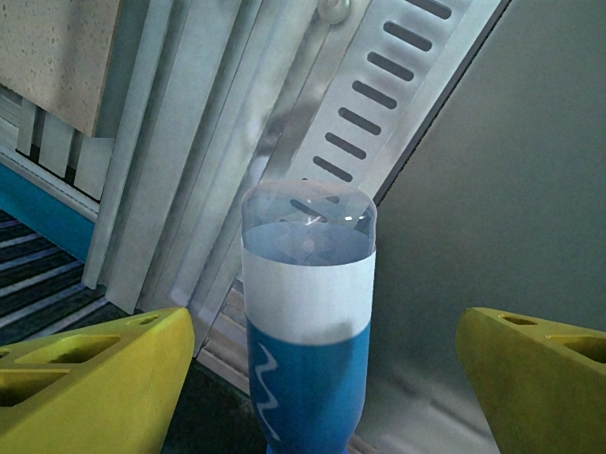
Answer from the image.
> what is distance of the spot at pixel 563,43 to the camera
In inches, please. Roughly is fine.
approximately 4 inches
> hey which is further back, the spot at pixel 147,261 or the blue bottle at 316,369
the spot at pixel 147,261
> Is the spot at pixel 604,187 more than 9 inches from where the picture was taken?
no
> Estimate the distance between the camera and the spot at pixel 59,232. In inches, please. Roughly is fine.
approximately 8 inches
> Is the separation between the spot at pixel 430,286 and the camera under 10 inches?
yes
